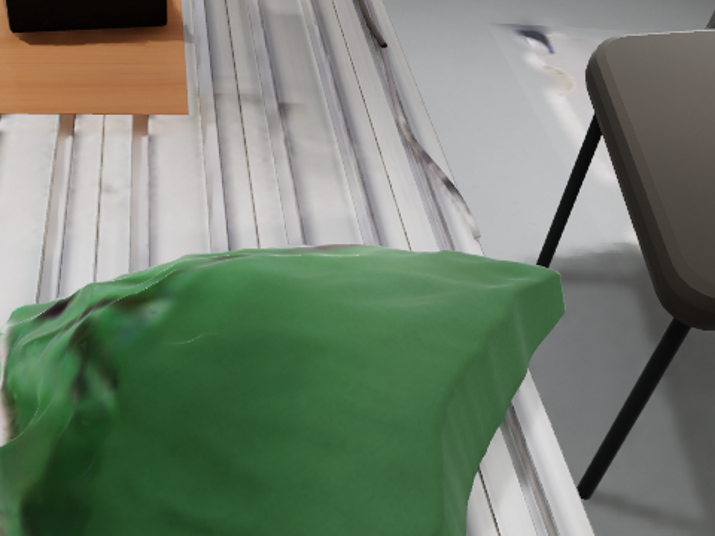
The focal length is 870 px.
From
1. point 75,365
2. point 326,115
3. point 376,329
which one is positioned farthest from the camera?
point 326,115

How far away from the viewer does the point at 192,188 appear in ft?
1.725

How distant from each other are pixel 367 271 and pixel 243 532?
14.1 centimetres

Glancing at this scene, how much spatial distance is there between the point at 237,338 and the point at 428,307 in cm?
9.4

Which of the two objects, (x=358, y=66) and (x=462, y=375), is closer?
(x=462, y=375)

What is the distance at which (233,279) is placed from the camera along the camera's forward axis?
0.363m

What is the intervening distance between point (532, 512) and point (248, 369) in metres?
0.164

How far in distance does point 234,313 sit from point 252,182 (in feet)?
0.657

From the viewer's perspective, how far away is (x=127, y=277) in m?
0.380

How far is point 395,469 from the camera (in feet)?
1.094

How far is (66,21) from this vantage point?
2.050 ft

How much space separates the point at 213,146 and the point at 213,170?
26 millimetres

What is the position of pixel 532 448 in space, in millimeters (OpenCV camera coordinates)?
(85, 88, 420)

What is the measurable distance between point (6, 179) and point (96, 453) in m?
0.248

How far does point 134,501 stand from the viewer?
311 mm

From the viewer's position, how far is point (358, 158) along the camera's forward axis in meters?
0.572

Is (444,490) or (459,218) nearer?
(444,490)

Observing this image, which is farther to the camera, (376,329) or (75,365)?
(376,329)

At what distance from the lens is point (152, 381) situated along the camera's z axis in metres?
0.323

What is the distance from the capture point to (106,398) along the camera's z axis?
0.326 metres

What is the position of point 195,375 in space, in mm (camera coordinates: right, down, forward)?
(-60, 40, 326)

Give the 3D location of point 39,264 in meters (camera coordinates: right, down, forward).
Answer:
(-0.168, -0.002, 0.463)

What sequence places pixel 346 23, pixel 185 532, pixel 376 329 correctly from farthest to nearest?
1. pixel 346 23
2. pixel 376 329
3. pixel 185 532
